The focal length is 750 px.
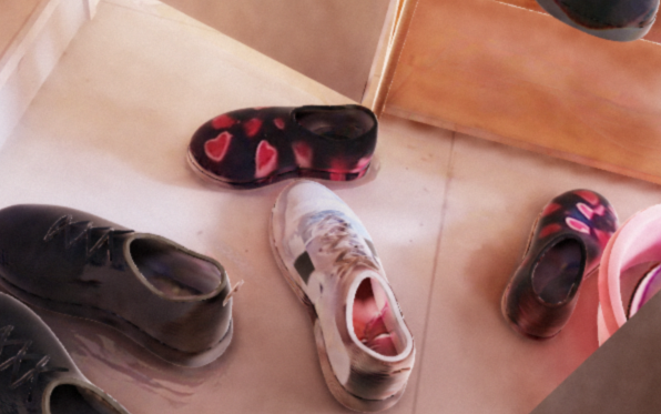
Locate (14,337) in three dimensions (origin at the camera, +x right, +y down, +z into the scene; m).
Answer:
(-0.252, 0.104, 0.597)

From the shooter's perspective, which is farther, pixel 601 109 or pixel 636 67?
pixel 636 67

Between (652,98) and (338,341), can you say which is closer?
(338,341)

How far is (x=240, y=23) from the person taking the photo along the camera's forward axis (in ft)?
2.65

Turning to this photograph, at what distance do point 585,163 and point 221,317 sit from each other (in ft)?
1.60

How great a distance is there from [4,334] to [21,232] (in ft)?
0.36

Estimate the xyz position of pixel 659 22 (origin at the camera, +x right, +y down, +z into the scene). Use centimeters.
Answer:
(32.6, -18.2, 74.7)

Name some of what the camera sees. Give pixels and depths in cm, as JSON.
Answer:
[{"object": "black shoe", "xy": [138, 300], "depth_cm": 63.7}, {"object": "black heart slipper", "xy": [219, 141], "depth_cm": 78.9}]

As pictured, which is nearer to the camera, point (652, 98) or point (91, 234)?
point (91, 234)

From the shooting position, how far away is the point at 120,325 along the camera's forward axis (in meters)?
0.69

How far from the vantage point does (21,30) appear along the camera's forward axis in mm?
768

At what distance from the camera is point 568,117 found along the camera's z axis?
0.92 metres

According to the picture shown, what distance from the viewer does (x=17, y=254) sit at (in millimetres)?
663

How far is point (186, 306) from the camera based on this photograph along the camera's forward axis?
618mm

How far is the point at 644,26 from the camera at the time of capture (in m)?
0.68

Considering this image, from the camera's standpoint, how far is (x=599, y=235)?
0.80m

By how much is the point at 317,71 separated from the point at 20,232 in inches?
13.32

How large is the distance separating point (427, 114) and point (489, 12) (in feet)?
0.75
